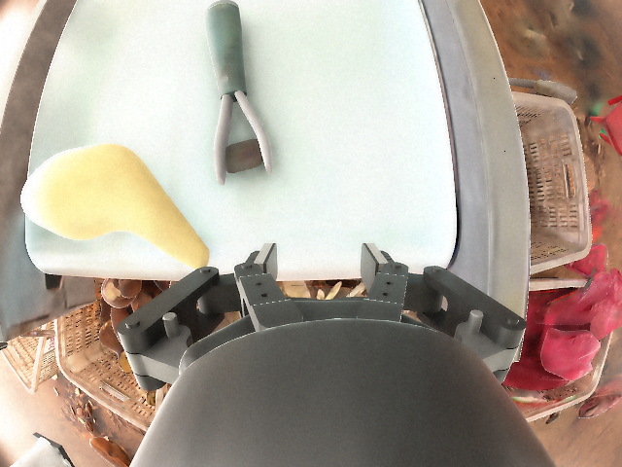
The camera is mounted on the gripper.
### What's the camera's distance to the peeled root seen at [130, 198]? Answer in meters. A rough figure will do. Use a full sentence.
Relative to the camera, the peeled root seen at [130, 198] sits at a depth of 0.17 m.

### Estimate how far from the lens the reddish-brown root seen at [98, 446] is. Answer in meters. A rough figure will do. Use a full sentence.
From the viewpoint of this photo, the reddish-brown root seen at [98, 446] is 0.74 m away.

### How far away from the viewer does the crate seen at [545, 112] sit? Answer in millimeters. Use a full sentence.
The distance between the lens and the crate seen at [545, 112] is 474 mm.

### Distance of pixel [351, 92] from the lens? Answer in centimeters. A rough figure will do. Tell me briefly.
The z-distance from the camera to pixel [351, 92] is 23 cm.

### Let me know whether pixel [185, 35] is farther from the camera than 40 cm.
No

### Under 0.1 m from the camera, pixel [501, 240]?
No

